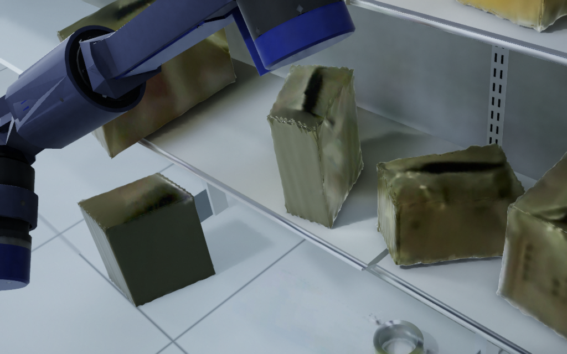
Input: camera to the brown box near column 164, row 248 distance pls
Give it in inches.
Output: 66.7 inches
Input: Compute the depth difference, the point at column 4, row 278 minus the point at column 299, row 39. Give it in inches.
Output: 7.5 inches
Input: depth of the point at column 141, row 225
Give it in inches.
Output: 64.1 inches
Input: depth of the point at column 312, row 95
Give it in inches.
Output: 38.1 inches
Input: What's the distance from my viewpoint to the point at column 154, row 188 in inches?
Output: 66.2 inches
